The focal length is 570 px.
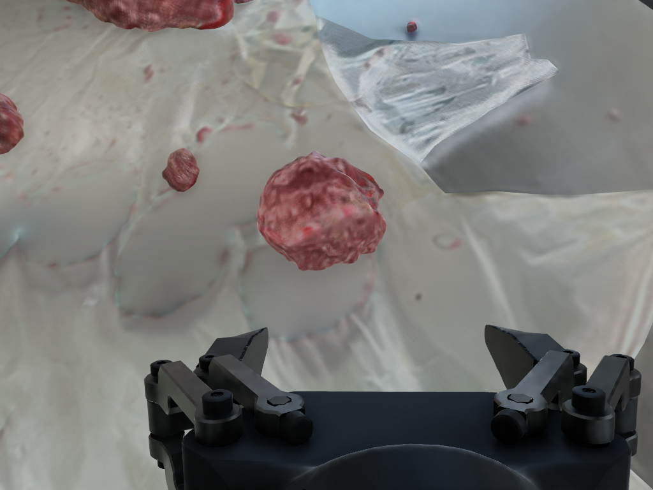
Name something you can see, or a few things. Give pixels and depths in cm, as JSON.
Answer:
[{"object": "meat chunk", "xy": [176, 167], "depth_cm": 39.8}, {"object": "red meat portion", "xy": [332, 205], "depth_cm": 32.5}]

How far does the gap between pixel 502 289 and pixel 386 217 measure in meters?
0.087

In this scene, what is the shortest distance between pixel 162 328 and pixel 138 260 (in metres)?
0.055

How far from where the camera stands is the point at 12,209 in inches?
15.82

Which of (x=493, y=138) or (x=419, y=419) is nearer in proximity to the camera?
(x=419, y=419)

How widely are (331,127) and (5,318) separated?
0.257 meters

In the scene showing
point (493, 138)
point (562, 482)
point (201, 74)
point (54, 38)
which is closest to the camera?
point (562, 482)

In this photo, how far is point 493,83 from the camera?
441 mm

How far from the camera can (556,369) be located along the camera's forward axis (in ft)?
0.450

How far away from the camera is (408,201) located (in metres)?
0.372

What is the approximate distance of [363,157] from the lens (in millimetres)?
408

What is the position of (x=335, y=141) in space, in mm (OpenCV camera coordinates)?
(7, -77, 422)

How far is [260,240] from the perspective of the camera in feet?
1.228

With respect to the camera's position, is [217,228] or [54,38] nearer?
[217,228]

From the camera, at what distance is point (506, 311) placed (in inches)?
12.86

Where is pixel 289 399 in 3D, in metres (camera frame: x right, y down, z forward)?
(-0.008, 0.034, 0.125)

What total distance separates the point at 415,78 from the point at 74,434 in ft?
1.148

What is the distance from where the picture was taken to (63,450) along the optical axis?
0.295 metres
